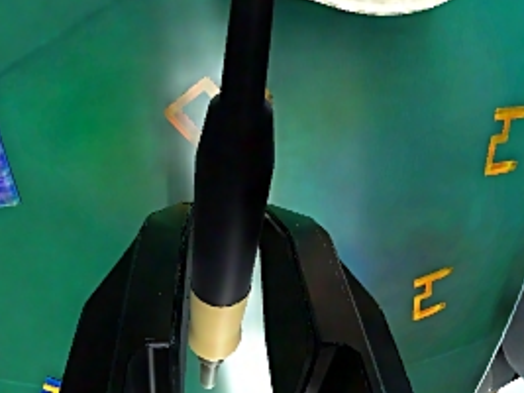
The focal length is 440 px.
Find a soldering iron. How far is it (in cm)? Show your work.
Location: (236, 166)
Endpoints: (206, 113), (272, 116)
Apparent size = √((272 - 206)² + (116 - 113)²) = 66 px
Real size ≈ 1.1 cm
Distance from the camera = focal length · real size / apparent size = 440 · 1.1 / 66 = 7.3 cm
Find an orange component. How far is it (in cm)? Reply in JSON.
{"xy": [179, 124], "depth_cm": 15.8}
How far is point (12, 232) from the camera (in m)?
0.18
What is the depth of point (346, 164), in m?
0.17
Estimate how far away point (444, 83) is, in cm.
16.1
